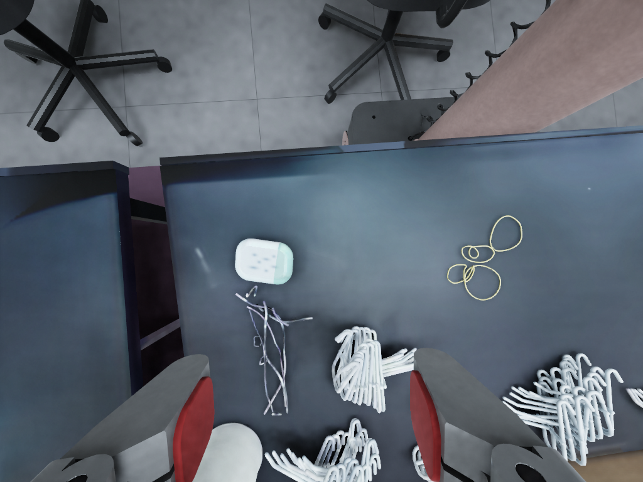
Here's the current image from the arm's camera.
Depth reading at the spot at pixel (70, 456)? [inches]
2.5
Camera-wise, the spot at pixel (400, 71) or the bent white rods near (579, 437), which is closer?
bent white rods near (579, 437)
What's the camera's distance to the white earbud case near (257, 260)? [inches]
8.5
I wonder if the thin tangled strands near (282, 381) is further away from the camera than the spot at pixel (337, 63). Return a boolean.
false
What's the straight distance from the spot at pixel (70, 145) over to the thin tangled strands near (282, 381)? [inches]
56.7
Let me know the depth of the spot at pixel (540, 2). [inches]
41.7
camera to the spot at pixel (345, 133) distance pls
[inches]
34.5
